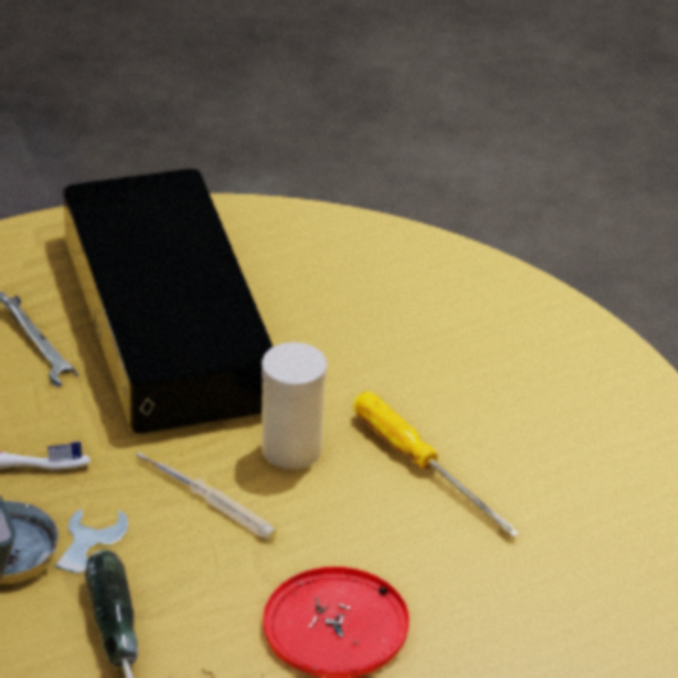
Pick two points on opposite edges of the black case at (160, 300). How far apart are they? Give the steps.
Real span: about 14.3 cm
Endpoints: (94, 323), (242, 272)
Span in pixels = sqrt((242 - 94)^2 + (323 - 272)^2) = 157 px
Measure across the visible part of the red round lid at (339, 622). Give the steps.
Real span: about 12.0 cm
Endpoints: (263, 622), (408, 622)
Span in pixels = 408 - 263 = 145 px
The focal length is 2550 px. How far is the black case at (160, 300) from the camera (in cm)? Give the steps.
Distance = focal length * real span / span in pixels = 2550 * 14.3 / 157 = 232.3 cm
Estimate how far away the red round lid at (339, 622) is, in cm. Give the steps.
Distance = focal length * real span / span in pixels = 2550 * 12.0 / 145 = 211.0 cm
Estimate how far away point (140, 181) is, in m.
2.449
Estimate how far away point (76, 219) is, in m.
2.395
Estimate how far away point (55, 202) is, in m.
3.729
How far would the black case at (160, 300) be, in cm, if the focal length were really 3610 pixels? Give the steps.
Distance = focal length * real span / span in pixels = 3610 * 14.3 / 157 = 328.8 cm
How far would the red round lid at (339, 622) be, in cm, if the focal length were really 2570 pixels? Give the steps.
Distance = focal length * real span / span in pixels = 2570 * 12.0 / 145 = 212.7 cm
